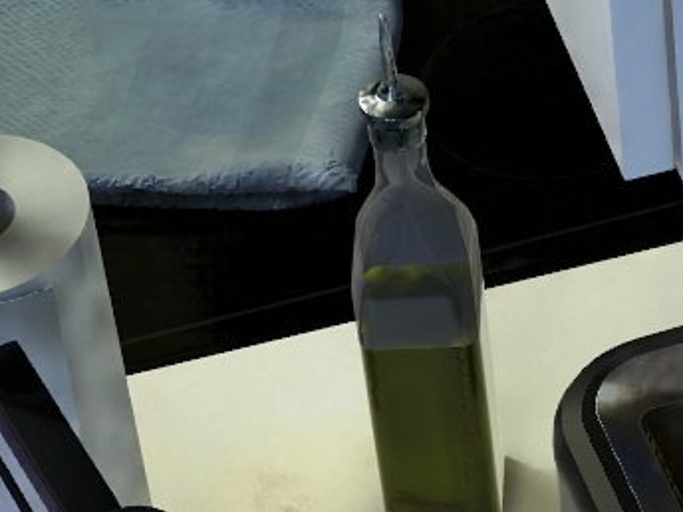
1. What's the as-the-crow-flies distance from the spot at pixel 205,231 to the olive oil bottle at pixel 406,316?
0.30 m
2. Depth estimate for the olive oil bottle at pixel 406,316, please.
1.87 m
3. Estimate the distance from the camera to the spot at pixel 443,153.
2.18 m
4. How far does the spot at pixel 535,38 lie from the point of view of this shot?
2.24 m
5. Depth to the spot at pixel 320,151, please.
2.15 m
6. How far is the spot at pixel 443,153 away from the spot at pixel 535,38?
0.10 m
